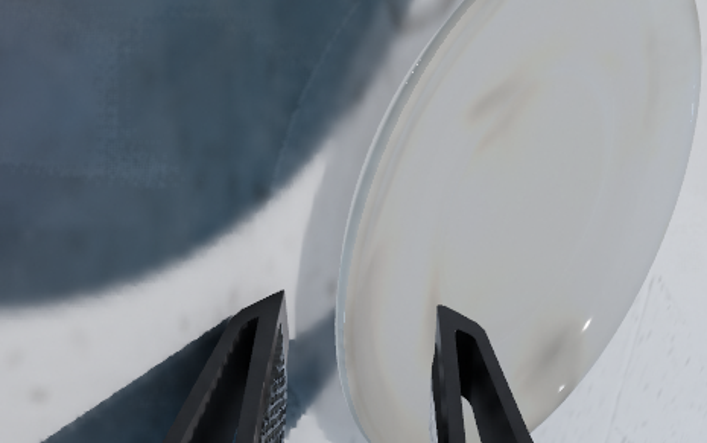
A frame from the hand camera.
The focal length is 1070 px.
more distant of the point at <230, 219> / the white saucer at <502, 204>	white saucer at <502, 204>
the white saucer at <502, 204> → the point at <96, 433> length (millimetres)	90
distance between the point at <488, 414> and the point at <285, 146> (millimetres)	51
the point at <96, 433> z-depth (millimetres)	159
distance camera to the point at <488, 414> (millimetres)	160
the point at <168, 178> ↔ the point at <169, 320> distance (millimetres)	23
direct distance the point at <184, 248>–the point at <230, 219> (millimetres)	9
